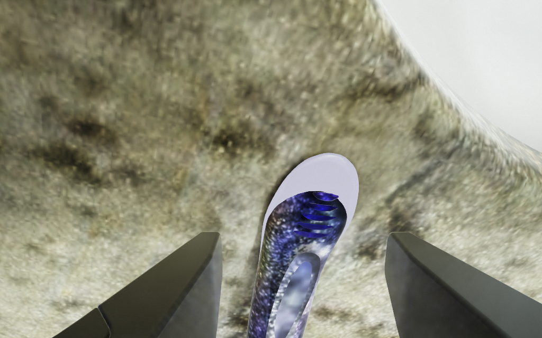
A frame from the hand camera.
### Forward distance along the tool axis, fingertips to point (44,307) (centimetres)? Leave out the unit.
2.0

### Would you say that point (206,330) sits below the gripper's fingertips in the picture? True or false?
True

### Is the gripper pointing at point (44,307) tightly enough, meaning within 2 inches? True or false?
False

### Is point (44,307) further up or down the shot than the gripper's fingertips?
Down

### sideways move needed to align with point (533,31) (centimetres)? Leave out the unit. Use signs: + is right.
+8.5

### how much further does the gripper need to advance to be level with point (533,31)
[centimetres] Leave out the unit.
8.2

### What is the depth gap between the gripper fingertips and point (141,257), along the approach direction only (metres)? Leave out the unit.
0.013

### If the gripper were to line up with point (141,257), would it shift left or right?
left

